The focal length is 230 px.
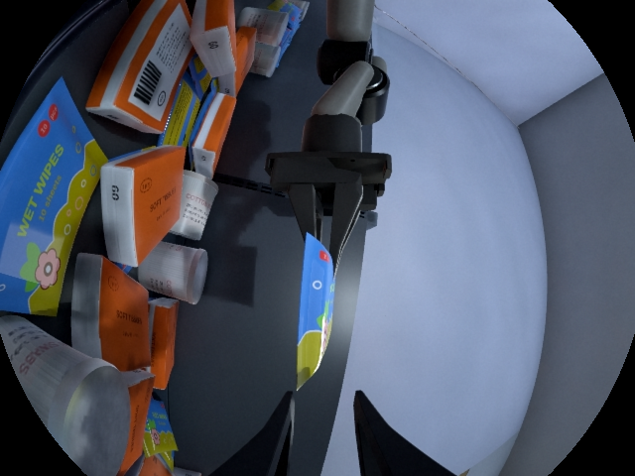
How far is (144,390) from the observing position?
0.139m

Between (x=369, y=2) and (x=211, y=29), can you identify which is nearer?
(x=211, y=29)

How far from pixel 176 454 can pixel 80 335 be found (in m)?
0.373

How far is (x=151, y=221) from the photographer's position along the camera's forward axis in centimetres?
16.1

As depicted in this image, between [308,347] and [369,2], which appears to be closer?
[308,347]

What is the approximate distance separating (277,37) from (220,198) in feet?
1.004

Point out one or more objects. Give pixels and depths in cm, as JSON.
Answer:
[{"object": "wipes packet", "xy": [317, 336], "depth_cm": 12.7}, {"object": "orange tissue pack", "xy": [215, 137], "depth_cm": 26.6}]

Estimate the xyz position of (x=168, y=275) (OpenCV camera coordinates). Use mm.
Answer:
(-180, 45, 233)

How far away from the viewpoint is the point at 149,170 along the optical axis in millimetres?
139

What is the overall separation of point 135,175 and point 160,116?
7.1 centimetres

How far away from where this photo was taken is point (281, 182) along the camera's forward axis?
16.8 cm

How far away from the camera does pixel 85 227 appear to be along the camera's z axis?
0.116 metres

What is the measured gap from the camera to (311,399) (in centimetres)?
32.4

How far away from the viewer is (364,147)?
0.445 metres

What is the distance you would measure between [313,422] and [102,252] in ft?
1.339

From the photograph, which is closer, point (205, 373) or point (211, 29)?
point (211, 29)

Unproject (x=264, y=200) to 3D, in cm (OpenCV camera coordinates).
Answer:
(-8.6, -6.0, 36.1)

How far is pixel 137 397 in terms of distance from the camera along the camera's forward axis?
0.123 metres
